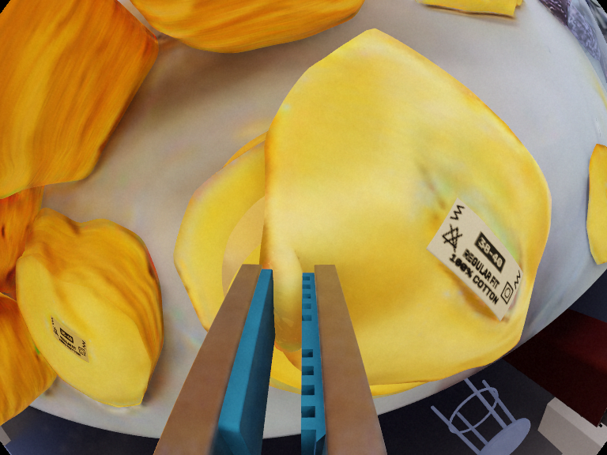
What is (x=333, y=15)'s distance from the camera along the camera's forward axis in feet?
0.53

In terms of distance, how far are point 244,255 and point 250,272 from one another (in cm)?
5.4

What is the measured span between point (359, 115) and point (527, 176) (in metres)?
0.10

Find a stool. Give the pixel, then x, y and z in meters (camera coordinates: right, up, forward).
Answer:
(499, 438), at (0.764, -0.823, 0.533)

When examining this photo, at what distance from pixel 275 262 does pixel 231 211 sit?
0.06 meters

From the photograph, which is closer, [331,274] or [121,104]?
[331,274]

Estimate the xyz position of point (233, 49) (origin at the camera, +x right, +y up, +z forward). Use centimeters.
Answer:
(-5.8, 14.9, 17.2)

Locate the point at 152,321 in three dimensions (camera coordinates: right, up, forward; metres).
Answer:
(-0.123, -0.076, 0.174)

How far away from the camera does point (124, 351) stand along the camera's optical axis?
157mm

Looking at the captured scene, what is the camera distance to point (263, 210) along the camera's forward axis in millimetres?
115

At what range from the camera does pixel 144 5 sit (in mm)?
94

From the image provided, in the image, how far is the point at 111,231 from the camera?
0.18 m

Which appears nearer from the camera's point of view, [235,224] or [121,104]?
[235,224]

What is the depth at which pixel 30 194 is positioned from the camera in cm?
16.5

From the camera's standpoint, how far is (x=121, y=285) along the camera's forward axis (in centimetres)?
16.0

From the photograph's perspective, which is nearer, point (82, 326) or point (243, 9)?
point (243, 9)

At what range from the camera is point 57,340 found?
0.15m
